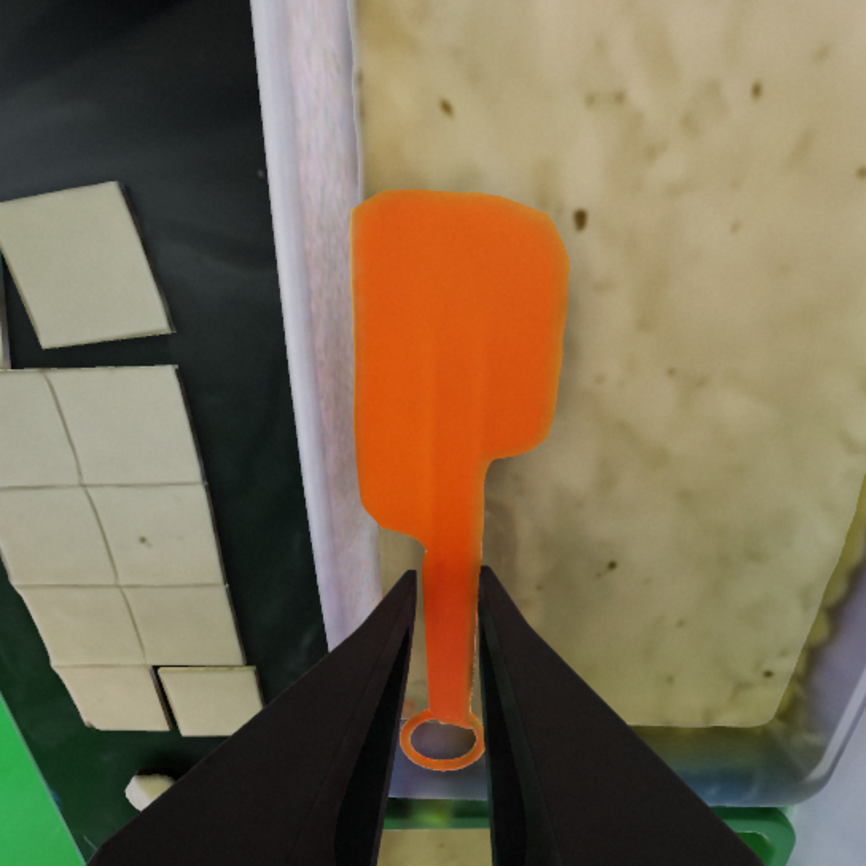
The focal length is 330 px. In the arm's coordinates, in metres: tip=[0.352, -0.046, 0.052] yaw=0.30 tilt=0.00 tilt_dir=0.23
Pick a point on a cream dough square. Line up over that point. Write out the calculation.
Cream dough square: pixel (179, 640)
Where the gripper would land: (451, 525)
Offset right in the picture ≈ -0.140 m
Offset up in the picture ≈ -0.086 m
Picture right, in the arm's axes = (cos(yaw), sin(yaw)) = (cos(0.30), sin(0.30)) = (0.955, 0.296)
Picture up, in the arm's axes = (-sin(yaw), cos(yaw)) = (-0.296, 0.955)
Move = offset right · picture right + offset up · picture up = -0.140 · (0.955, 0.296) + (-0.086) · (-0.296, 0.955) = (-0.108, -0.124) m
Target = tip + move = (0.352, -0.046) + (-0.108, -0.124) = (0.244, -0.170) m
Distance to move = √((-0.108)² + (-0.124)²) = 0.164 m
Lined up before the move (within 0.02 m)? 0.164 ≥ 0.02, so no
